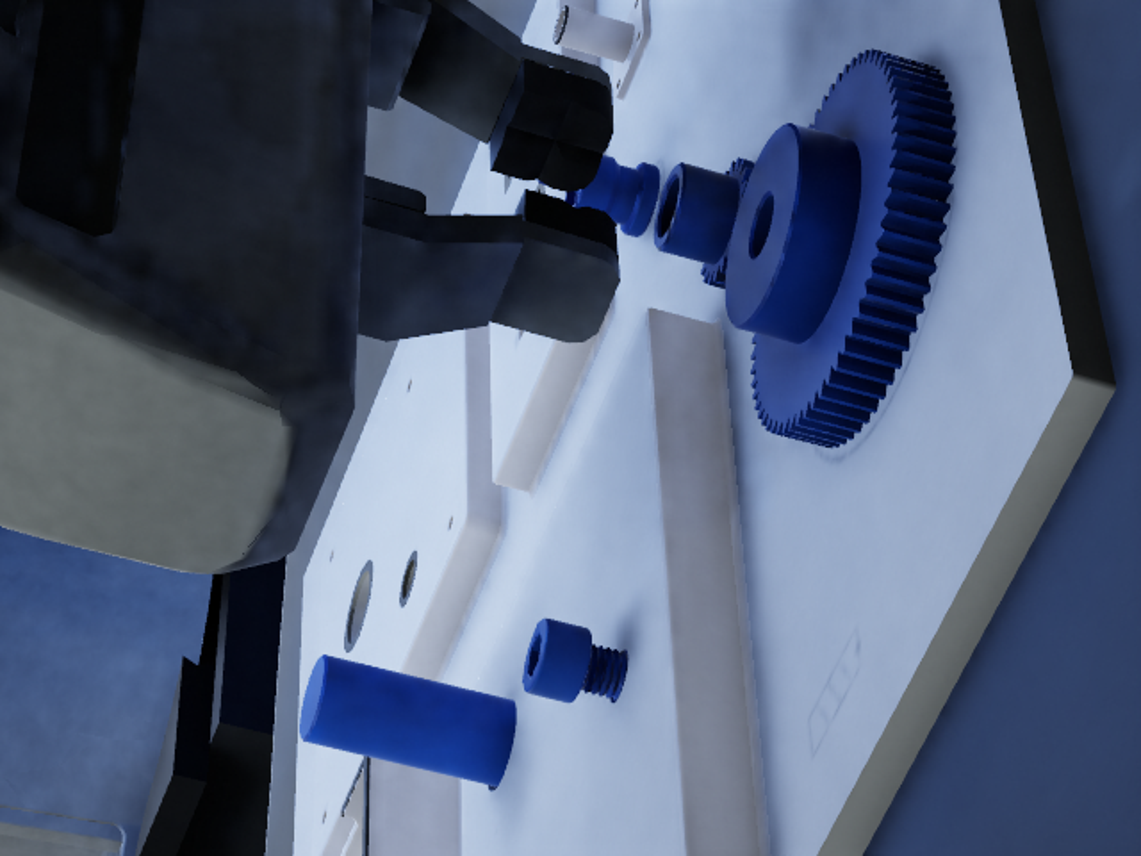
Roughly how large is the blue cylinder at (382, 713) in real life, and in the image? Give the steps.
True size ≈ 3.9 cm
Endpoints: (305, 695), (513, 746)
Apparent size = √((513 − 305)² + (746 − 695)²) = 214 px
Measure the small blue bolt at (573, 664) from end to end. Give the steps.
True size ≈ 1.7 cm
Endpoints: (527, 653), (625, 677)
Apparent size = √((625 − 527)² + (677 − 653)²) = 101 px
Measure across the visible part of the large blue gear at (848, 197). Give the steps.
True size ≈ 6.2 cm
Endpoints: (781, 436), (890, 53)
Apparent size = √((890 − 781)² + (436 − 53)²) = 398 px
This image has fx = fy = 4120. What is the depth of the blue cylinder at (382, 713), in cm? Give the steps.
Distance from the camera = focal length × true size / apparent size = 4120 × 3.9 / 214 = 75.1 cm
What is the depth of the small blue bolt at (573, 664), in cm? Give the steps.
Distance from the camera = focal length × true size / apparent size = 4120 × 1.7 / 101 = 69.3 cm
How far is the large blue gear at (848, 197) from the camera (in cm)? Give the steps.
Distance from the camera = focal length × true size / apparent size = 4120 × 6.2 / 398 = 64.2 cm
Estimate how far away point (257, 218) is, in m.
0.63
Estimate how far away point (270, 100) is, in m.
0.65
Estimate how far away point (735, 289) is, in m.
0.65
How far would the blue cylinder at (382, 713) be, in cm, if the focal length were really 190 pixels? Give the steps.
Distance from the camera = focal length × true size / apparent size = 190 × 3.9 / 214 = 3.5 cm
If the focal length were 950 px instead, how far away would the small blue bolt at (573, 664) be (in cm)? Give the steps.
Distance from the camera = focal length × true size / apparent size = 950 × 1.7 / 101 = 16.0 cm
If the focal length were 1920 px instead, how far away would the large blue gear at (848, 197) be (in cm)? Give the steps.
Distance from the camera = focal length × true size / apparent size = 1920 × 6.2 / 398 = 29.9 cm
